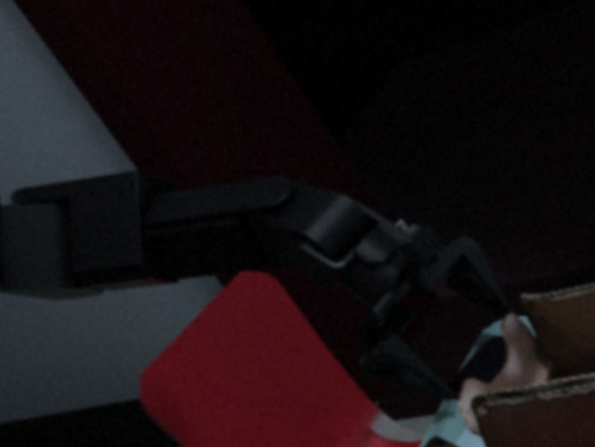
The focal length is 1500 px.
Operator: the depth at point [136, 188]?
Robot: 1.45 meters.
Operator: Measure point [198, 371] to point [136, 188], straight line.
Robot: 0.38 meters.
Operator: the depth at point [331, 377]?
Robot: 1.84 meters.
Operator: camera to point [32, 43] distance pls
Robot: 2.31 meters.
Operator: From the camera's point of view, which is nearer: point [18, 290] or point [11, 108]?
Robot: Point [18, 290].
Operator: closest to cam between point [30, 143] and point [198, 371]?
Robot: Point [198, 371].
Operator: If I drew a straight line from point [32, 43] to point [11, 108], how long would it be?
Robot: 0.16 meters.
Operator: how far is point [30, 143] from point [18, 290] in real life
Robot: 1.03 meters.
